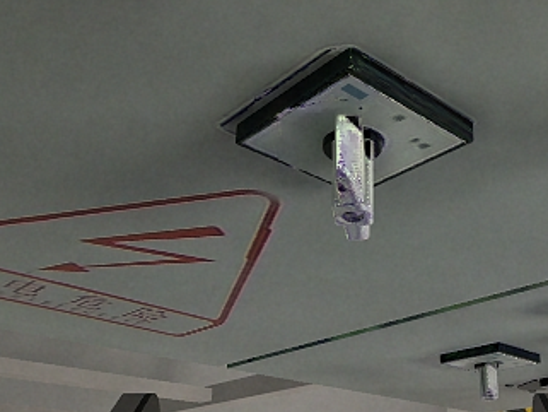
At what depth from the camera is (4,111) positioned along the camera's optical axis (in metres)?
0.220

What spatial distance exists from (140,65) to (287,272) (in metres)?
0.161

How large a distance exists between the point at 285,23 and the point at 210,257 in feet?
0.538

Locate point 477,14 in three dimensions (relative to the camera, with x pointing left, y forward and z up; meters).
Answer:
(-0.048, 0.165, 0.045)

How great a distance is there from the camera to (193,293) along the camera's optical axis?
37.0 cm

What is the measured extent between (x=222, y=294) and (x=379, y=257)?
0.098 meters

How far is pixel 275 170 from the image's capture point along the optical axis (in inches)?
9.51

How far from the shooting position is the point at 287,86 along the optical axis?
0.647 ft

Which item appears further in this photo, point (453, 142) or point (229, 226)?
point (229, 226)

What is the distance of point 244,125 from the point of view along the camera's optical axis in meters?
0.212

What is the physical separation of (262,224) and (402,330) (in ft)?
0.576

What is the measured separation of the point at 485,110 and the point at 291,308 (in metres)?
0.213

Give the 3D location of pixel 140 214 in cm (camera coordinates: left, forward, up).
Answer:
(5.0, 28.2, -0.4)

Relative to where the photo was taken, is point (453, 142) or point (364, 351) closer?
point (453, 142)

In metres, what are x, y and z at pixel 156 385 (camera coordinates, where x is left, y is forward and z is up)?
(0.217, 1.324, -0.335)

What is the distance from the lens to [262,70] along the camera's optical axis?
0.192 metres

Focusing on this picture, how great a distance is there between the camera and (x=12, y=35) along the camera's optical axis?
0.187m

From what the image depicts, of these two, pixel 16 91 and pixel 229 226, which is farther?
pixel 229 226

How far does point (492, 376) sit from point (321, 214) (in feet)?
0.809

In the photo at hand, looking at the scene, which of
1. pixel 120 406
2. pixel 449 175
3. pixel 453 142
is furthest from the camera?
pixel 449 175

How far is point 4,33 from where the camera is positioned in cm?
18.6

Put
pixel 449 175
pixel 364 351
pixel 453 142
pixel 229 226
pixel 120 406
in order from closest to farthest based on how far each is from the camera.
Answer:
pixel 120 406, pixel 453 142, pixel 449 175, pixel 229 226, pixel 364 351

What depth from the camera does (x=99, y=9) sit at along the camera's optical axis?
0.575ft
